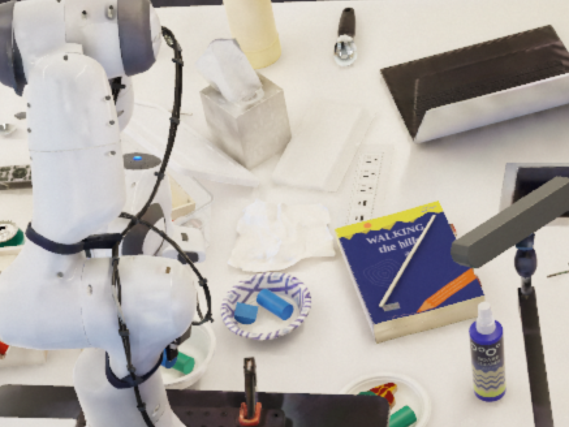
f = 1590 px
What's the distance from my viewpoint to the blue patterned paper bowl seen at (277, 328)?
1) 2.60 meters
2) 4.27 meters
1

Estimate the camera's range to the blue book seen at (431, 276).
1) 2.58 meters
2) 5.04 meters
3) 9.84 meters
1

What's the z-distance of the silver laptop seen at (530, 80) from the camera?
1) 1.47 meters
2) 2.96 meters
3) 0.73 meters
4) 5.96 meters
2

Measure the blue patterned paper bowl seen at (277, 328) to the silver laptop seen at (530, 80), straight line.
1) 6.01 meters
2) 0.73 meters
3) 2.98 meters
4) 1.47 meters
2

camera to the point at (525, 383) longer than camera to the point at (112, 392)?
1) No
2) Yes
2

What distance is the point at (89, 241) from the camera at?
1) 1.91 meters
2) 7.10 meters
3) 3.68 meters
1

